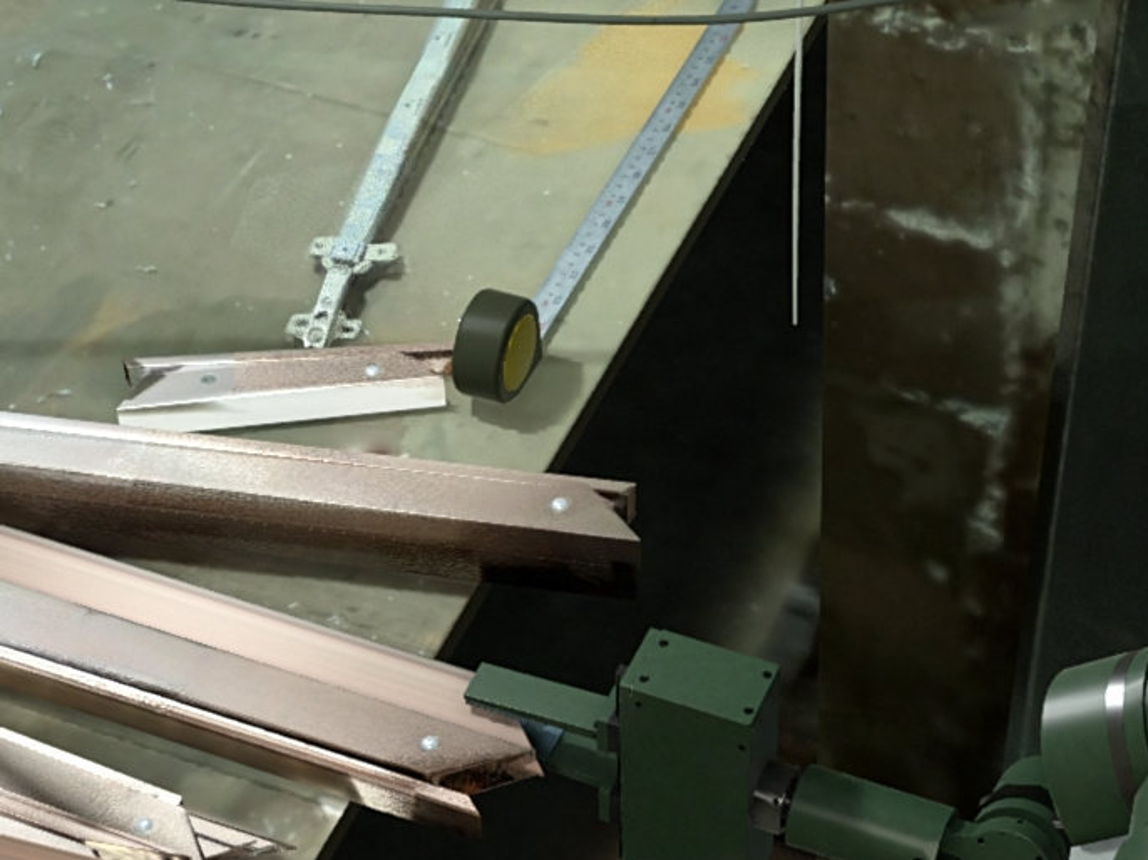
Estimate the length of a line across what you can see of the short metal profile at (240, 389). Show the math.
Physical size: about 18.1 cm
Endpoints: (129, 395), (443, 380)
Apparent size = sqrt((443 - 129)^2 + (395 - 380)^2) = 314 px
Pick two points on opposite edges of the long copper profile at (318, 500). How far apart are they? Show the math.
Physical size: about 6.2 cm
Endpoints: (312, 560), (325, 448)
Apparent size = sqrt((325 - 312)^2 + (560 - 448)^2) = 113 px
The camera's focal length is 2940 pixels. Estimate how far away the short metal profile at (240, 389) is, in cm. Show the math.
Distance = focal length * physical size / apparent size = 2940 * 18.1 / 314 = 169.5 cm
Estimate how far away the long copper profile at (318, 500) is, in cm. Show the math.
Distance = focal length * physical size / apparent size = 2940 * 6.2 / 113 = 161.3 cm
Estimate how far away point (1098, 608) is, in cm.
180.4
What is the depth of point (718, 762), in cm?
147.8
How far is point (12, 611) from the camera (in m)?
1.586
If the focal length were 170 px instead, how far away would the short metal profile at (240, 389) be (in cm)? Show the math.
Distance = focal length * physical size / apparent size = 170 * 18.1 / 314 = 9.8 cm
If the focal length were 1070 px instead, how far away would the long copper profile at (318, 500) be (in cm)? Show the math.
Distance = focal length * physical size / apparent size = 1070 * 6.2 / 113 = 58.7 cm
